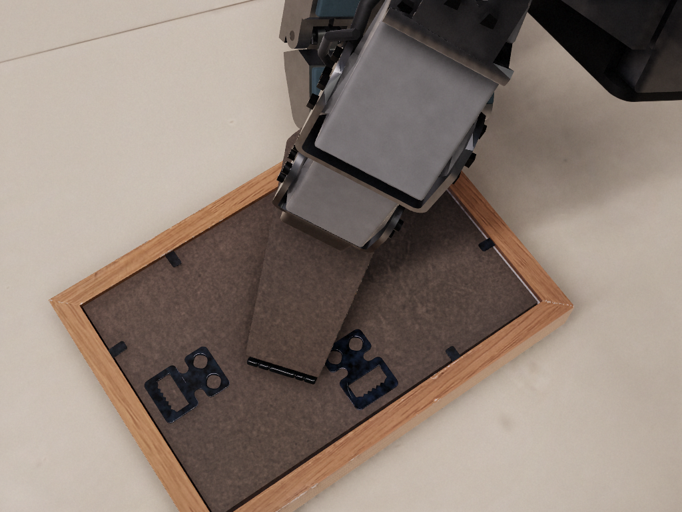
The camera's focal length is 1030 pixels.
How far back from the lens is the spot at (x=561, y=37) in centimeters?
=> About 25.6 cm.
Find the distance between the spot at (x=214, y=265) and the camera. I need it in centimeters.
=> About 41.5 cm.
What's the distance to the spot at (x=481, y=401) from the camera position in centimeters?
=> About 42.2 cm.
How far away does the spot at (x=246, y=427) sit from the point where this was shot in centimeters?
=> About 38.9 cm.
If I drew a straight line from the spot at (x=252, y=456) to the spot at (x=246, y=427), how long would it be in centimeters?
=> About 1.1 cm.
Quick sanity check: the spot at (x=252, y=456) more than 27 cm out from the camera? (yes/no)
=> Yes.
Tell me which of the spot at (x=462, y=58) and the spot at (x=575, y=424) sits nearer to the lens.
=> The spot at (x=462, y=58).
